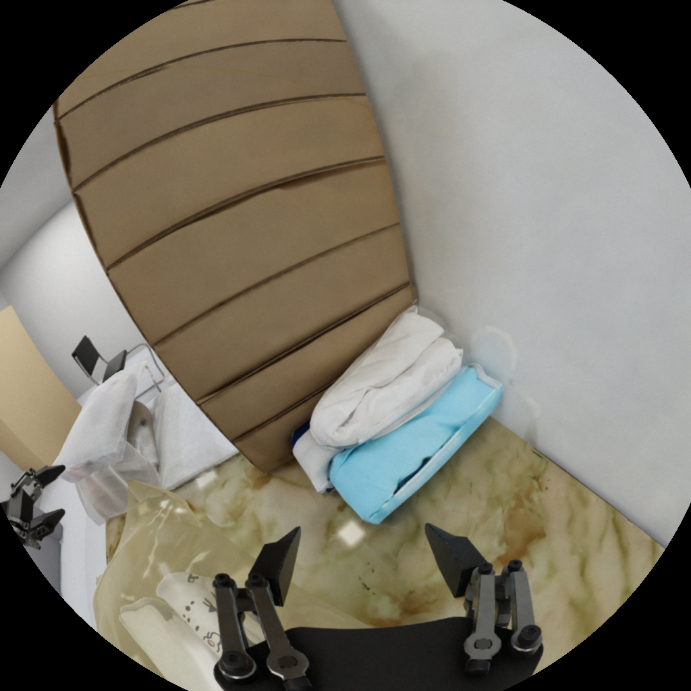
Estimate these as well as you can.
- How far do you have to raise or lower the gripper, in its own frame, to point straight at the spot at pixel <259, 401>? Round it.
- Go 0.07 m up.
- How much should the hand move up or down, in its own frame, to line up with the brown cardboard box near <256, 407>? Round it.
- Move 0.06 m up.
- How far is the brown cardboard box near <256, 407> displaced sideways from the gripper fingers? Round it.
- Should be 0.12 m left.
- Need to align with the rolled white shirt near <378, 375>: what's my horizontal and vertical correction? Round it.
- Adjust 0.03 m right and 0.10 m up.
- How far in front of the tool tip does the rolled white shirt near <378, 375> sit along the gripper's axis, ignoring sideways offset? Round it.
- Estimated 0.16 m.
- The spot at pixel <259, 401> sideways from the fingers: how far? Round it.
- 0.11 m left, approximately.
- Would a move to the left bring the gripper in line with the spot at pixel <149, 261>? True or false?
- True
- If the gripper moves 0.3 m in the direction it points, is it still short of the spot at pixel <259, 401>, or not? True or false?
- False
